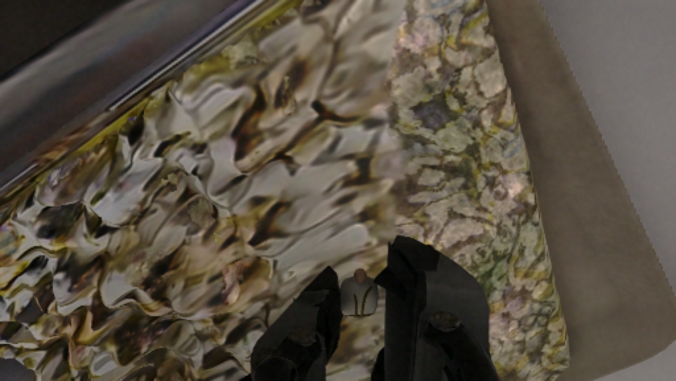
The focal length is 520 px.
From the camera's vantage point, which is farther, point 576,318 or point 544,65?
point 576,318

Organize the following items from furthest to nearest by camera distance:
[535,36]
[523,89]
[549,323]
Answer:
1. [549,323]
2. [523,89]
3. [535,36]

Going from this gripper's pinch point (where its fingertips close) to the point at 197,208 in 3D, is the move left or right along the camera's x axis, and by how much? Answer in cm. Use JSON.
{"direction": "left", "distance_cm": 6.6}

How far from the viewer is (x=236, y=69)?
0.582 ft

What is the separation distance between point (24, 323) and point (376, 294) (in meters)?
0.172

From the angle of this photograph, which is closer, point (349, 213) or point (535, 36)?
point (535, 36)

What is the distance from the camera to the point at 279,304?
22.6 centimetres

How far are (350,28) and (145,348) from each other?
0.560 ft

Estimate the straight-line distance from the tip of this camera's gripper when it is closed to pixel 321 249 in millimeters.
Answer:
34

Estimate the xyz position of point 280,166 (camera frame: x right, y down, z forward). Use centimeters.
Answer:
(-2.2, -1.0, 20.2)

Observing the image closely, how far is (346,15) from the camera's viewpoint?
17.3 cm

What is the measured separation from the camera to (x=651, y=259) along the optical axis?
0.732 feet

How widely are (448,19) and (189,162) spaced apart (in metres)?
0.108

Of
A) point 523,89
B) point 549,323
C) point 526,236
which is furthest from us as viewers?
point 549,323

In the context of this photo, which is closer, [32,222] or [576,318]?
[32,222]

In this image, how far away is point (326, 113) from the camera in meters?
0.187

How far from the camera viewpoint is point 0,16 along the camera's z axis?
89.6cm

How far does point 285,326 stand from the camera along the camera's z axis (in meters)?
0.153

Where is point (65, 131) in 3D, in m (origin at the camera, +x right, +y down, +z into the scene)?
(-0.101, -0.022, 0.191)

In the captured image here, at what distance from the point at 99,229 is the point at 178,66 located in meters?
0.080

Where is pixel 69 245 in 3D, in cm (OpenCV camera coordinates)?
(-11.4, 2.3, 22.0)

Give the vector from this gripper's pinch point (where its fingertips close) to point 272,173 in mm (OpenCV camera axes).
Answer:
(-33, -43, 11)

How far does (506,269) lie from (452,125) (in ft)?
0.250

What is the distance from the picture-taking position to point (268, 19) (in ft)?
0.589

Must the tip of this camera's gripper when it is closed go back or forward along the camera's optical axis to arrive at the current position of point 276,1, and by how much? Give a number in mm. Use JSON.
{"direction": "back", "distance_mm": 19}

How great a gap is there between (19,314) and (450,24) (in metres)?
0.222

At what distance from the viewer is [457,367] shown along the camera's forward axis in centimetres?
12.2
